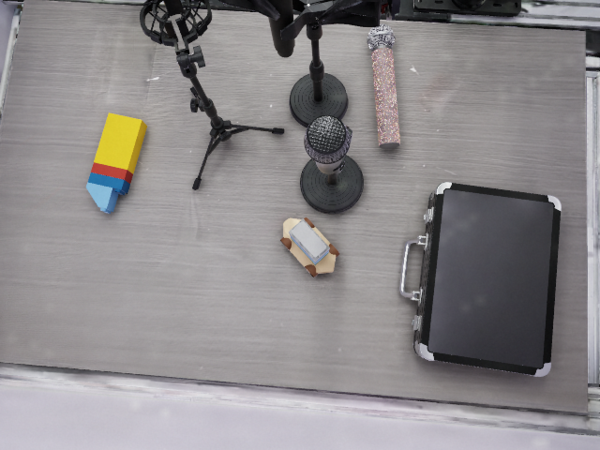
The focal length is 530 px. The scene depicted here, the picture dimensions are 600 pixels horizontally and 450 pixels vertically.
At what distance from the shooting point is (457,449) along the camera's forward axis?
0.721 m

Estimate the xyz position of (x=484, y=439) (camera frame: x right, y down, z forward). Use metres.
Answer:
(0.280, 0.325, 0.803)

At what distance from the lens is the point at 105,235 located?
96.7 centimetres

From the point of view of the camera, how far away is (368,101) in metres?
0.995

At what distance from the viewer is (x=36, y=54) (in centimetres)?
103.2

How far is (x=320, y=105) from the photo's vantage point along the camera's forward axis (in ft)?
3.191

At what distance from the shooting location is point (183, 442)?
648 millimetres

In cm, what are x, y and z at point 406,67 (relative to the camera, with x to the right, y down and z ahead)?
(20.2, -30.0, 100.4)

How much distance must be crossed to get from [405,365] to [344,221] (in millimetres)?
271

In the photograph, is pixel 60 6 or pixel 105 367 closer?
pixel 105 367

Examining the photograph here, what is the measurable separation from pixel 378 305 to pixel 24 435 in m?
0.565

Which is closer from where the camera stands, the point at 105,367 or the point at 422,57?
the point at 105,367

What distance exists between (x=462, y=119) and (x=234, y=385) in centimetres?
63.8

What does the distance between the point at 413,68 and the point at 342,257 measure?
1.262 feet

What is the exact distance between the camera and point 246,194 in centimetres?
97.2

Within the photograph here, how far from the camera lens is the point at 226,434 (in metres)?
0.705

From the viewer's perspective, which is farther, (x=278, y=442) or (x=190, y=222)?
(x=190, y=222)
